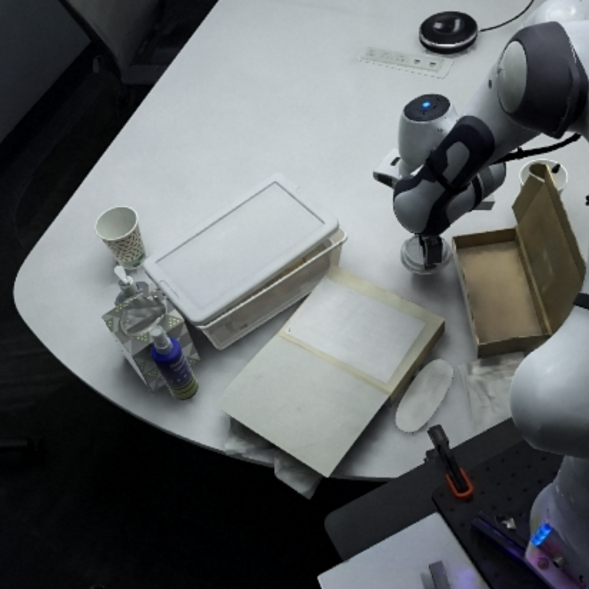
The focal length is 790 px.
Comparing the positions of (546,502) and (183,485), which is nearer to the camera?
(546,502)

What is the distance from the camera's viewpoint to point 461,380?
1.374 metres

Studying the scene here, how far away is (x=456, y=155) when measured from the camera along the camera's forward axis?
102.0cm

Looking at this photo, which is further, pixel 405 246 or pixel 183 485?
pixel 183 485

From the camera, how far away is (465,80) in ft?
5.994

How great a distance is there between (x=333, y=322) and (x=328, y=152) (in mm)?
487

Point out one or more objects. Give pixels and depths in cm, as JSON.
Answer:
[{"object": "paper cup", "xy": [113, 230], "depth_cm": 161.0}, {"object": "book", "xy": [275, 389], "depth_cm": 135.1}, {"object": "brown cardboard box", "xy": [536, 283], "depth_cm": 141.6}, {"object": "white container lid", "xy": [276, 208], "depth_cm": 150.4}]

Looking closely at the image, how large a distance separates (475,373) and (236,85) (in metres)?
0.970

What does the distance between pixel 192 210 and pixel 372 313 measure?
0.502 meters

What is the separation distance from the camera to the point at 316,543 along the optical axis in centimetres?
196.5

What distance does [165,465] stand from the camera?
2.148 metres

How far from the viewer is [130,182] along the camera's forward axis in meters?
1.780

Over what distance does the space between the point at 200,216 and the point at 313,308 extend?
385mm

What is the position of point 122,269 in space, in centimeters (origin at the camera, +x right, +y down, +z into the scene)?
(-30.6, -4.5, 139.7)

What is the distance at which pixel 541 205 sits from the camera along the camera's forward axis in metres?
1.418

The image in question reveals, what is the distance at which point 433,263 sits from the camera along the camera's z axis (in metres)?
1.383

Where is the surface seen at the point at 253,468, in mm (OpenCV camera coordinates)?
(-110, 467, 2109)
